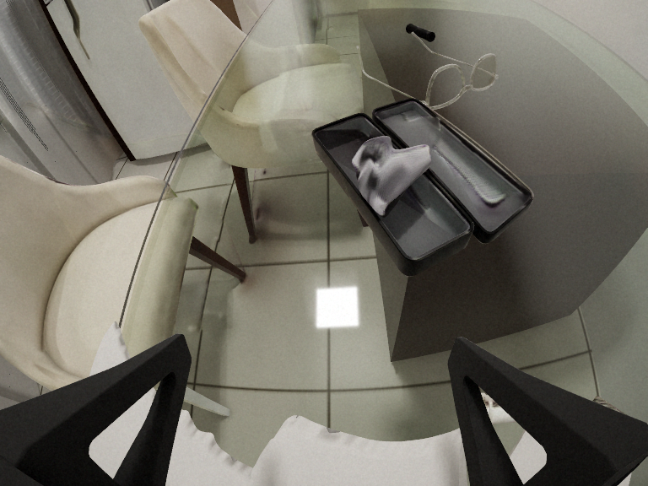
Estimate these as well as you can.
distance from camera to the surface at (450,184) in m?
0.244 m.
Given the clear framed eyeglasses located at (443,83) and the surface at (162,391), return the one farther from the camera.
The clear framed eyeglasses located at (443,83).
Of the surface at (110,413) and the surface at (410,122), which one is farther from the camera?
The surface at (410,122).
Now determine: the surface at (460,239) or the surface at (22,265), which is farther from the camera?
The surface at (22,265).
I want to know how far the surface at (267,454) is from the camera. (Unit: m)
0.157 m.
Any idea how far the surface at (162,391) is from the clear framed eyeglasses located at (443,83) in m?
0.365 m.
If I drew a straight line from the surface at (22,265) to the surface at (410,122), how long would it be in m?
0.979 m.
